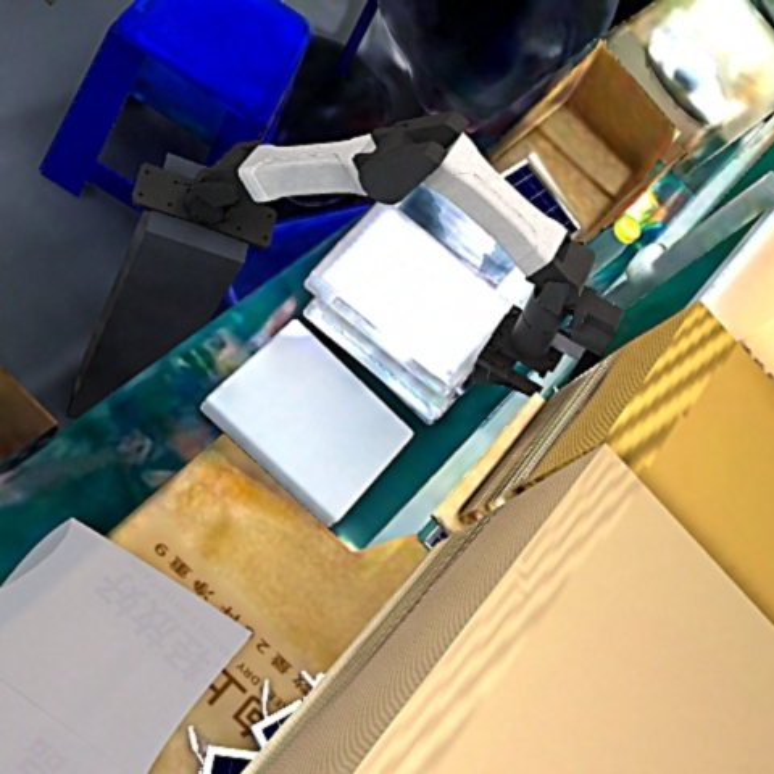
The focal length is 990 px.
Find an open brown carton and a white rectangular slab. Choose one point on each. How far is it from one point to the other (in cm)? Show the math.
Open brown carton: pixel (584, 112), depth ~ 193.2 cm
White rectangular slab: pixel (302, 410), depth ~ 134.8 cm
Offset in the image plane ~ 70.8 cm
Depth offset = 193.2 - 134.8 = 58.4 cm
Distance = sqrt(offset in the image plane**2 + depth offset**2) = sqrt(70.8**2 + 58.4**2) = 91.8 cm
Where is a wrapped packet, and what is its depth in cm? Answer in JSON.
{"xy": [416, 389], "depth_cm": 140.6}
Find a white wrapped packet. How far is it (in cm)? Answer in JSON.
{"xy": [408, 265], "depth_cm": 142.6}
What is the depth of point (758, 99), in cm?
218.1
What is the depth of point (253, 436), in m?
1.30
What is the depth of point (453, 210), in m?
1.55
